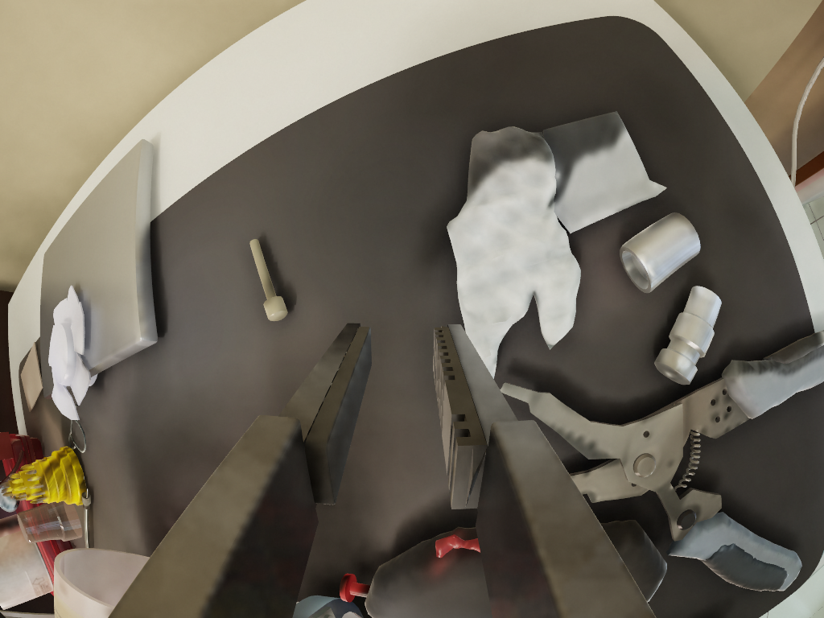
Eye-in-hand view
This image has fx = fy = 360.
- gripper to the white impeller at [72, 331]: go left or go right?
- left
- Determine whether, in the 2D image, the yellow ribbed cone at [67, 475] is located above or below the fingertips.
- below
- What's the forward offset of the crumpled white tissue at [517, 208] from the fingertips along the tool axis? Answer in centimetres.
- 3 cm
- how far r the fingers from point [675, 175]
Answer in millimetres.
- 134 mm
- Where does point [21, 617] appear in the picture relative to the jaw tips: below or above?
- below
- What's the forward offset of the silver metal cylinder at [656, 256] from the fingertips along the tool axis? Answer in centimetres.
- 1 cm
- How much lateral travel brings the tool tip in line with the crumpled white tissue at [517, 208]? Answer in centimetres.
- right: 4 cm
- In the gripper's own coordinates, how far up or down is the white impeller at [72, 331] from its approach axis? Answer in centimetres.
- down: 2 cm
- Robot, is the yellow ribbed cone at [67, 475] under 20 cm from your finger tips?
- no
